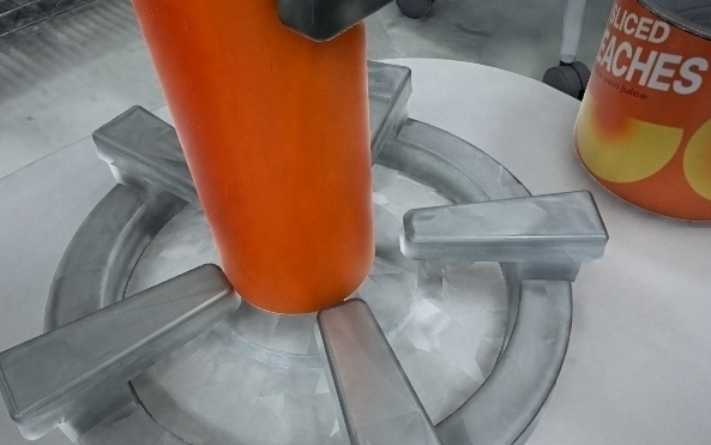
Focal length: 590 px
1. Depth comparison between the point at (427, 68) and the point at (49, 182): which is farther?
The point at (427, 68)
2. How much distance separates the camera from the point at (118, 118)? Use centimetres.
16.9 cm
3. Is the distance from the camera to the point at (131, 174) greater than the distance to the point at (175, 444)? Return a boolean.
True
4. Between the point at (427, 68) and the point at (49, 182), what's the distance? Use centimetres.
13.9 cm
